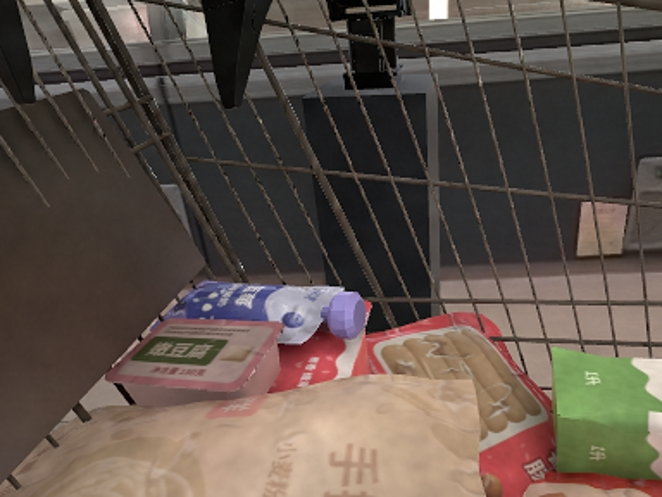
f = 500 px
I want to know how far the small tub located at [230, 356] is from the camera.
The range from the camera to the small tub located at [230, 356] is 11.5 inches.
What's the range from the camera to the shopping cart located at [107, 239]?
From the viewpoint of this photo, the shopping cart located at [107, 239] is 13.0 inches away.
Distance, the shopping cart located at [107, 239] to the small tub located at [230, 356]?
As the crow flies, the shopping cart located at [107, 239] to the small tub located at [230, 356] is 4.5 inches.
What's the z-distance of point [207, 61] from the camera?
The distance between the lens and point [207, 61] is 49.2 inches.
So how far away from us is point [352, 61] in this picture?
From the viewpoint of this photo, point [352, 61] is 23.2 inches away.
Looking at this photo, what's the depth of point [176, 78]?
The distance from the camera to point [176, 78] is 50.1 inches.
how far point [293, 275] from point [176, 78]
The vector from point [293, 275] to point [176, 78] has a length of 24.0 inches.
In terms of distance from the camera, does point [573, 26] exceed point [547, 233]?
No
